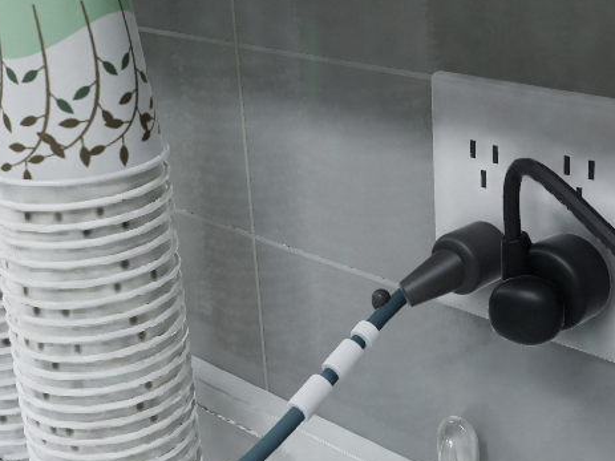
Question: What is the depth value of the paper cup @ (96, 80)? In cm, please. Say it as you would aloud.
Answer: fifty-three centimetres

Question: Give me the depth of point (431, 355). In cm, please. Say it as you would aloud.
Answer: fifty-seven centimetres

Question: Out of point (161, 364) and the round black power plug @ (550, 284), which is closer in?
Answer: the round black power plug @ (550, 284)

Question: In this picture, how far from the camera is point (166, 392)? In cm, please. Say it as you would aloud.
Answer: fifty-nine centimetres

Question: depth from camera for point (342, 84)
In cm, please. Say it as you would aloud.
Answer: fifty-seven centimetres

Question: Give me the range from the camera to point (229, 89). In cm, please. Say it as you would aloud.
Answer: sixty-four centimetres

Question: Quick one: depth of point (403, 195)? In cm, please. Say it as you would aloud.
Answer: fifty-six centimetres

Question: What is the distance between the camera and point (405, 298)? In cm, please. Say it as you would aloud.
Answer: fifty centimetres

